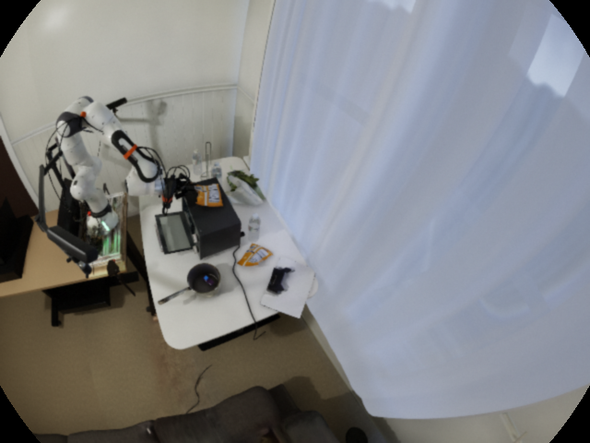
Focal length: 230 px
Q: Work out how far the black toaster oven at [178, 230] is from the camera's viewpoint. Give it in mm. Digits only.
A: 1131
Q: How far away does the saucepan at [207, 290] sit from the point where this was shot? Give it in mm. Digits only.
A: 1001
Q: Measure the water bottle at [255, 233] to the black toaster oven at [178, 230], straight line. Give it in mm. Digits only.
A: 423
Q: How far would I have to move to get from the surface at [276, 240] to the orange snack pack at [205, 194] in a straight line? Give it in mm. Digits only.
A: 460
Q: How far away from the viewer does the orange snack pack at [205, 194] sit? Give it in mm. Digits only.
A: 1054
